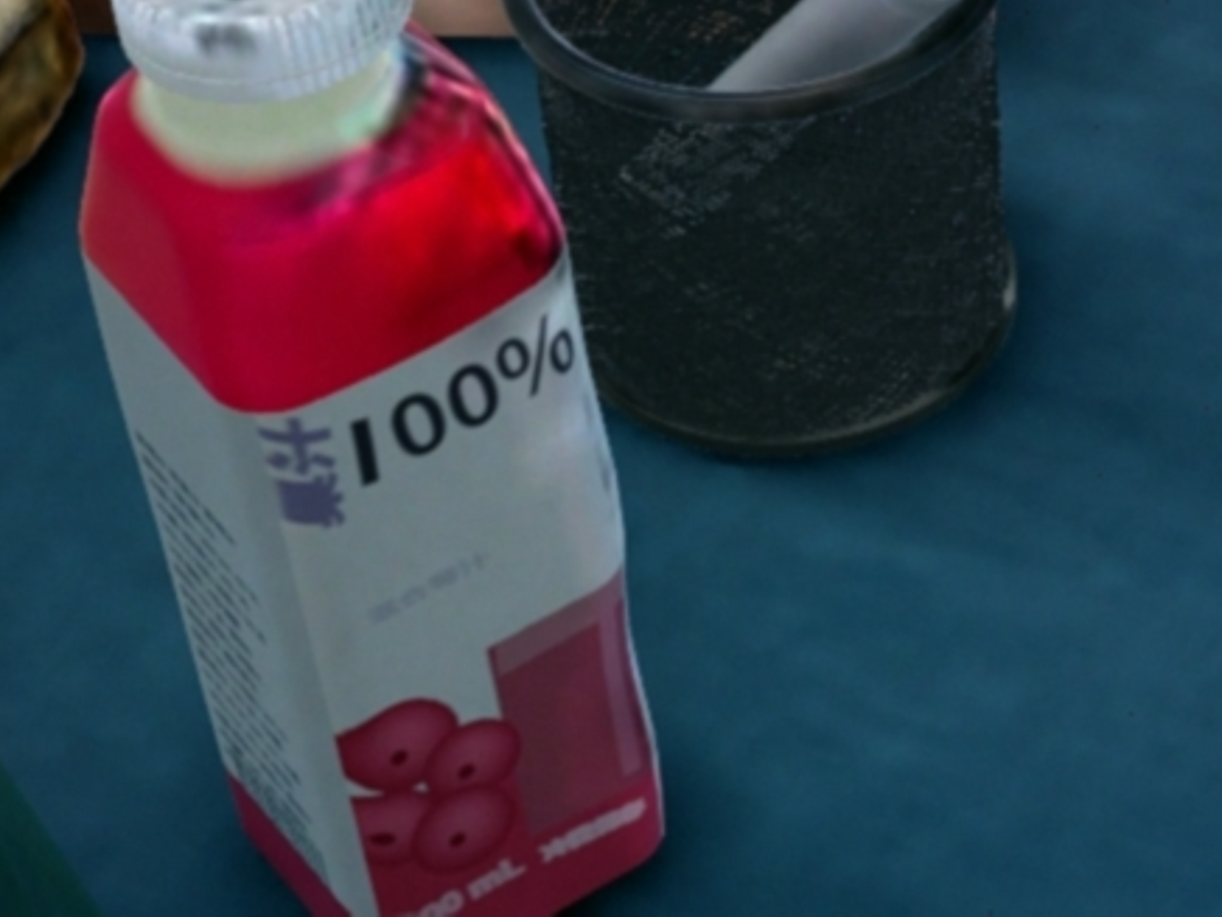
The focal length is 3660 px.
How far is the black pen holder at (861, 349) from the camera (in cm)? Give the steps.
Actual size ≈ 8.1 cm
Edge pixels: (552, 183), (1000, 179)
Size in pixels = sqrt((1000 - 552)^2 + (183 - 179)^2) = 448 px
Depth = focal length * actual size / size in pixels = 3660 * 8.1 / 448 = 66.2 cm
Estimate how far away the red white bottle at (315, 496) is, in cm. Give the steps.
Actual size ≈ 7.1 cm
Edge pixels: (160, 529), (605, 436)
Size in pixels = sqrt((605 - 160)^2 + (529 - 436)^2) = 455 px
Depth = focal length * actual size / size in pixels = 3660 * 7.1 / 455 = 57.1 cm
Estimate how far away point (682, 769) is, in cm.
61.9
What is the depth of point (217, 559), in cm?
53.6
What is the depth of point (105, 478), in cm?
67.8
